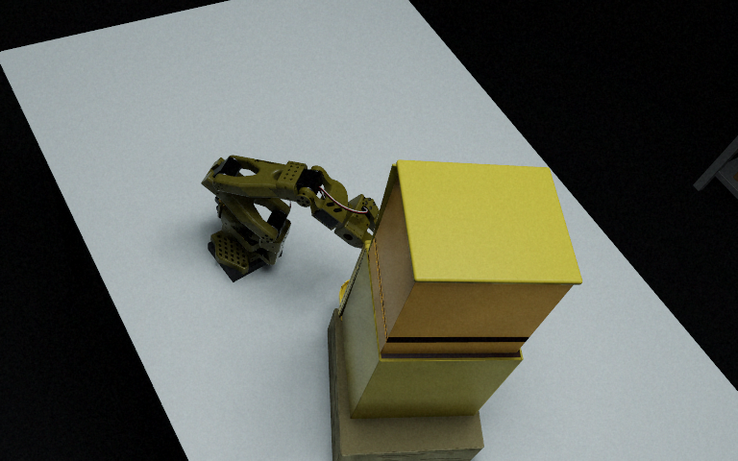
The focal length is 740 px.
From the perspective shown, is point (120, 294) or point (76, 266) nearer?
point (120, 294)

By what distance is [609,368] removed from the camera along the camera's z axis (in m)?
1.302

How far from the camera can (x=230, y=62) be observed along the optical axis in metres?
1.534

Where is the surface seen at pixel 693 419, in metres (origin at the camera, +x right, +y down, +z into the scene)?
(0.557, 0.324, 1.278)

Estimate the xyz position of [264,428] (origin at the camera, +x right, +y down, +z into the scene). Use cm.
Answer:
(-15.7, 29.9, 112.3)

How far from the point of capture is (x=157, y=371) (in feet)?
3.738

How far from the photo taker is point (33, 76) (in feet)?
4.634

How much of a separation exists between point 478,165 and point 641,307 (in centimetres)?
68.2

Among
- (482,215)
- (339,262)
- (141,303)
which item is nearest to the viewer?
(482,215)

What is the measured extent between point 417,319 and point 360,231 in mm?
253

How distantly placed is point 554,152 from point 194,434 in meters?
1.890

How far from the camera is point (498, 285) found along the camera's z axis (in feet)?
2.638

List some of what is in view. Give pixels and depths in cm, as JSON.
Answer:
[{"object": "yellow vending machine", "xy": [449, 347], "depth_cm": 92.7}]

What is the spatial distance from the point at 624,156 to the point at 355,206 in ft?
6.211

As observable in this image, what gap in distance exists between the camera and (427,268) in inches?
30.47

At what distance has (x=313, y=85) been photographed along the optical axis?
1544mm

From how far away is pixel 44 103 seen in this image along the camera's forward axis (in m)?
1.382

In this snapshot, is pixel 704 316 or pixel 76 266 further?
pixel 704 316
